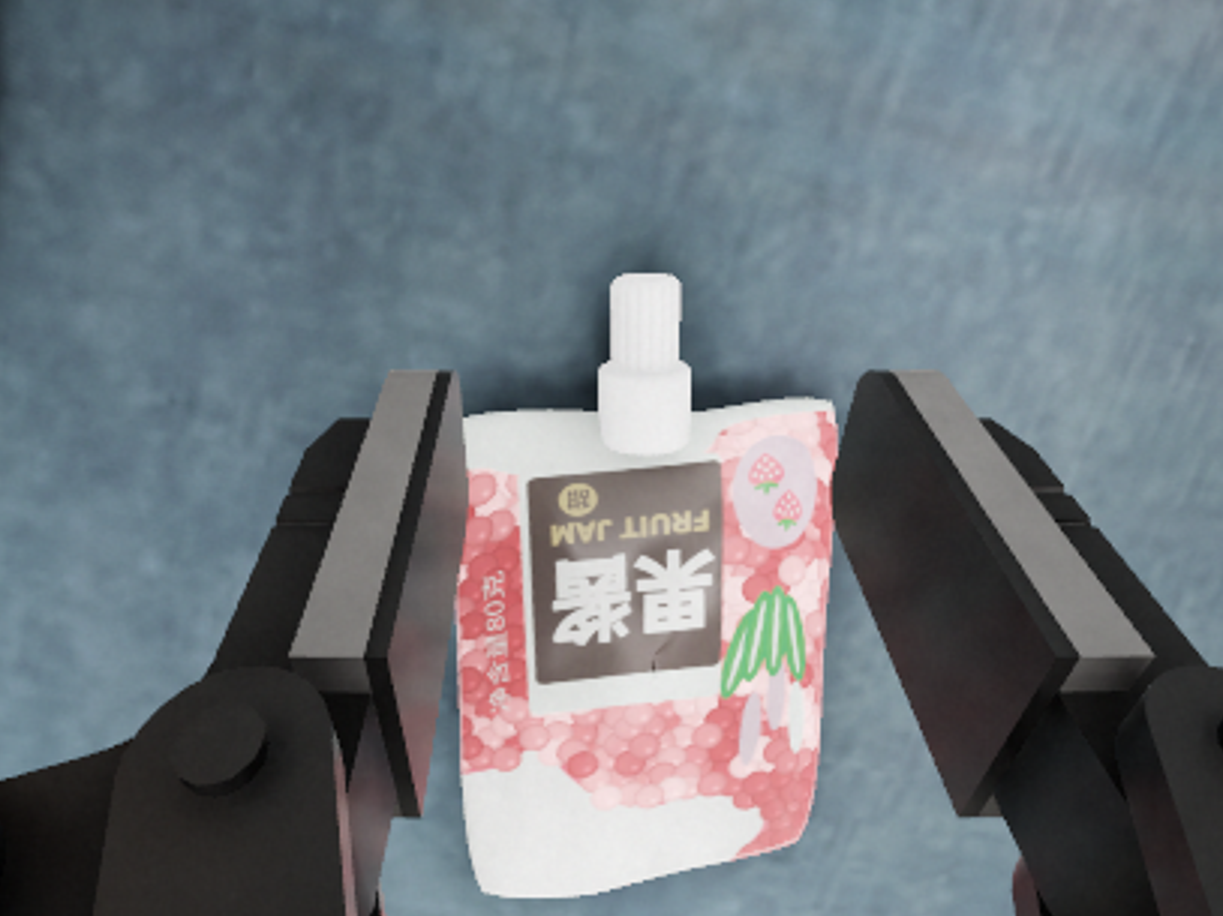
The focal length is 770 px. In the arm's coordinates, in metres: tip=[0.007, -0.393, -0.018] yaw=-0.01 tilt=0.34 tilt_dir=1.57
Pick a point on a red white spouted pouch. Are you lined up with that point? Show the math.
Red white spouted pouch: pixel (644, 506)
Where the gripper would land: (614, 329)
Offset right in the picture ≈ 0.006 m
Offset up in the picture ≈ -0.036 m
Picture right, in the arm's axes = (cos(yaw), sin(yaw)) = (cos(-0.01), sin(-0.01)) = (1.000, -0.010)
Picture up, in the arm's axes = (-sin(yaw), cos(yaw)) = (0.010, 1.000)
Move = offset right × picture right + offset up × picture up = 0.006 × (1.000, -0.010) + (-0.036) × (0.010, 1.000) = (0.006, -0.036) m
New position = tip + move = (0.007, -0.393) + (0.006, -0.036) = (0.013, -0.429) m
Distance to move = √(0.006² + (-0.036)²) = 0.036 m
Lined up (within 0.02 m)? 0.036 ≥ 0.02, so no
